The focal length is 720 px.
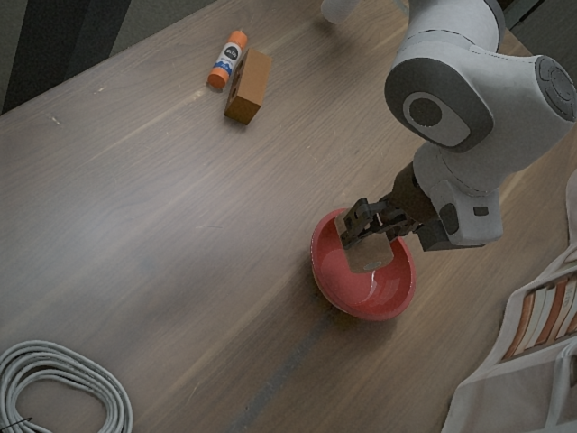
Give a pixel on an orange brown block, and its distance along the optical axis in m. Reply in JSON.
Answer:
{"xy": [257, 74], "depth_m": 1.056}

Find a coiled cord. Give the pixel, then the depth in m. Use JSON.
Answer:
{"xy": [104, 389], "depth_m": 0.792}

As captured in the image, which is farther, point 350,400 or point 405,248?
point 405,248

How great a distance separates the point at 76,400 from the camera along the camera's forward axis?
788mm

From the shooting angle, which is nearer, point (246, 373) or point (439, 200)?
point (439, 200)

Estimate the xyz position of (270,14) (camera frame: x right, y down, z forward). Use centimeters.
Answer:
(-2.9, -33.5, 120.4)

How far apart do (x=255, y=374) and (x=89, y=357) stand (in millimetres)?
204

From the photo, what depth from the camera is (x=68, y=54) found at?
1529 millimetres

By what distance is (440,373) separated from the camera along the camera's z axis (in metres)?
1.027

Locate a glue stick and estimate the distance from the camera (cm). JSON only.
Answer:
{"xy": [223, 60], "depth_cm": 107.3}

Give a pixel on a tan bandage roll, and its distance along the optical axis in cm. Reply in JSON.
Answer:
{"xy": [370, 247], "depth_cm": 90.6}

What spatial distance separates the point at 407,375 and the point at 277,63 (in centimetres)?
52.5

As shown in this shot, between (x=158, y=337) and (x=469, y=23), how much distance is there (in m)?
0.495

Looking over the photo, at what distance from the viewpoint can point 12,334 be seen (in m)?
0.789

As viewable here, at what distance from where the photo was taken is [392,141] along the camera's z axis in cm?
119.9

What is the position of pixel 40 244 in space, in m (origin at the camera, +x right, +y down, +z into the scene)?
(-0.292, 0.032, 0.849)

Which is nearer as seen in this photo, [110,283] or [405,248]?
[110,283]

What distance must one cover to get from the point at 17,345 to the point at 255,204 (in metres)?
0.378

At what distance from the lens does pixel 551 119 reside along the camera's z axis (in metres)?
0.668

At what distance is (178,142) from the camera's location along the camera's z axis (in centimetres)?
100.3

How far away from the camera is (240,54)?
43.47 inches
